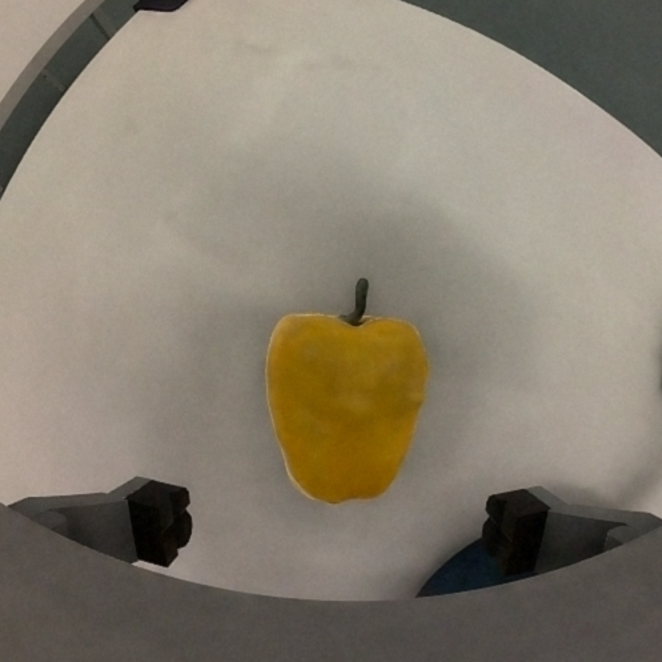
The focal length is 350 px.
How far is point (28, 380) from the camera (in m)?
0.195
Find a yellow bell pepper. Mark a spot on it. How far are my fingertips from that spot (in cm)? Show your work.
Where the fingertips would meet: pixel (337, 524), depth ≈ 7.6 cm
Yellow bell pepper: pixel (360, 382), depth ≈ 12.5 cm
Forward = object depth - fingertip depth = 12.5 - 7.6 = 4.9 cm
Right of the fingertips ≈ 0.8 cm
Down from the fingertips ≈ -2.6 cm
Distance = √(forward² + right² + down²) = √(4.9² + 0.8² + (-2.6)²) = 5.6 cm
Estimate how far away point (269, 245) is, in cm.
20.6
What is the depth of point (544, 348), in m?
0.194
